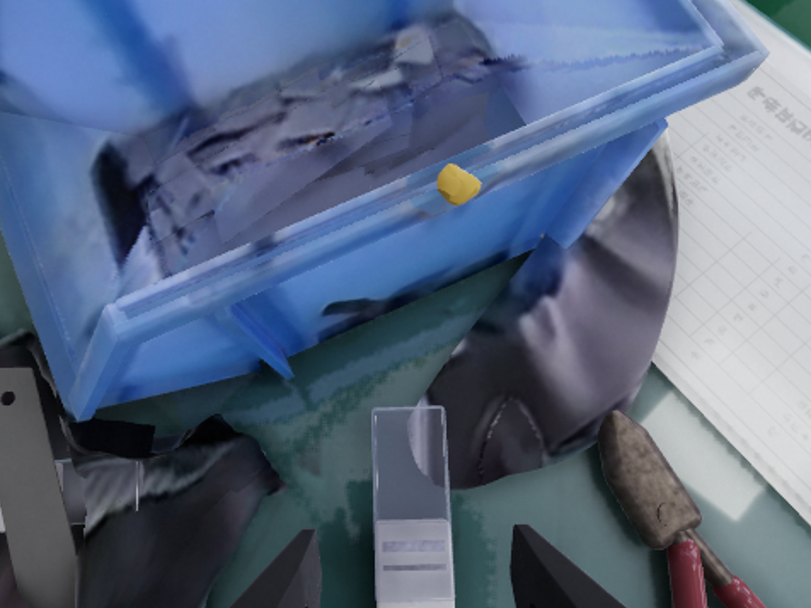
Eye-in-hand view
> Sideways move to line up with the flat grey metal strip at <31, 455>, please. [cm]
left 11.4
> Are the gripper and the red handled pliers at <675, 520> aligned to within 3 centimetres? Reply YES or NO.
NO.
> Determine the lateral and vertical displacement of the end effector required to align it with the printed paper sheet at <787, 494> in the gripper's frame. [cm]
right 11.6, down 1.9
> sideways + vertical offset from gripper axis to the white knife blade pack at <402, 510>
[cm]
left 0.1, down 1.9
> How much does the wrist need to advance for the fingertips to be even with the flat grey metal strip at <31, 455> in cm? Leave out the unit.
4.3
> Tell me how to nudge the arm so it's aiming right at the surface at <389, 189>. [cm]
left 0.6, up 7.0
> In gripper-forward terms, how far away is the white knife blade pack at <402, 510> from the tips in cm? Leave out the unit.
3.5
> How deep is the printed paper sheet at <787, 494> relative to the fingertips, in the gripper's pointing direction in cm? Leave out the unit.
4.4
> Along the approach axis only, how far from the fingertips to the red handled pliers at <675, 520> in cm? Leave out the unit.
3.4
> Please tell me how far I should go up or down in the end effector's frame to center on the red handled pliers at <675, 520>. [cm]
down 2.1
